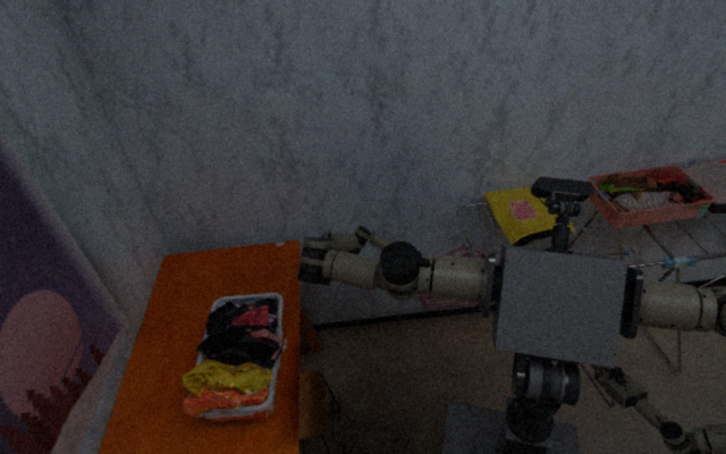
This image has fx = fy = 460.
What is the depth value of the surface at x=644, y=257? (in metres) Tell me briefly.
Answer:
It's 2.39 metres away.
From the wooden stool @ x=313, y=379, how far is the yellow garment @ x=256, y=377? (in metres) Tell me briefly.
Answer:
Around 0.58 metres, point to point.
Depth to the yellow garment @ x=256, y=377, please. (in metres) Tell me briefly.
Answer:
Somewhere near 1.30 metres.
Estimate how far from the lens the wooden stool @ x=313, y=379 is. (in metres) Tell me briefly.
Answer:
Estimated at 1.84 metres.
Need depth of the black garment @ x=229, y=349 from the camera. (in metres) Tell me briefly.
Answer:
Somewhere near 1.38 metres.
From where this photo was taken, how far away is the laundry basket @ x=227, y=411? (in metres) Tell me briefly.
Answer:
About 1.27 metres from the camera.
